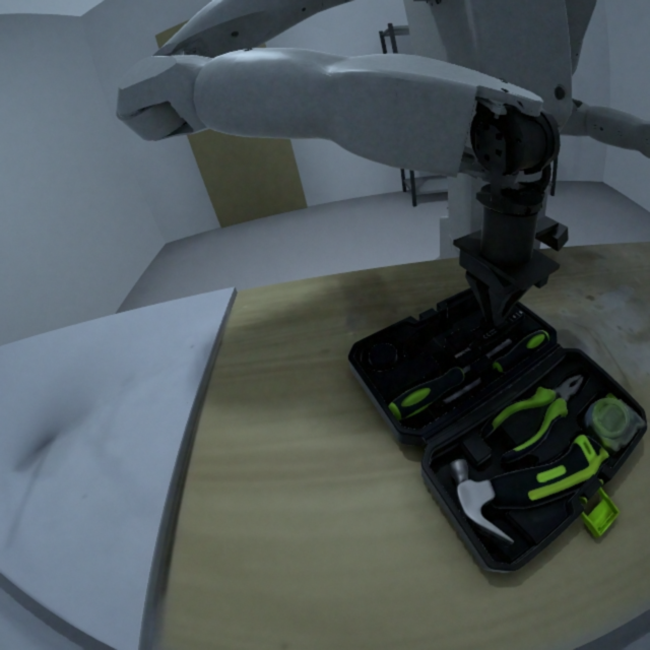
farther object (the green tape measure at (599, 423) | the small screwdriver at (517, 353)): The small screwdriver.
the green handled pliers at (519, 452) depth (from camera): 0.259 m.
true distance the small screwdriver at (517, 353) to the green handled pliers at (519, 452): 0.123 m.
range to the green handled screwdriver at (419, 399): 0.322 m.
